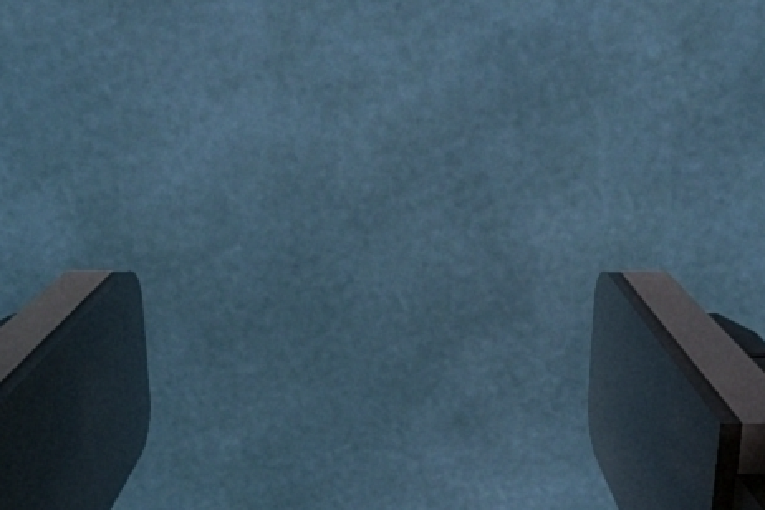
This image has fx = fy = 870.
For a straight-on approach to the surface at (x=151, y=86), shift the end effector 0.039 m left and 0.024 m up.
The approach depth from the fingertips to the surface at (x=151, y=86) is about 0.059 m.
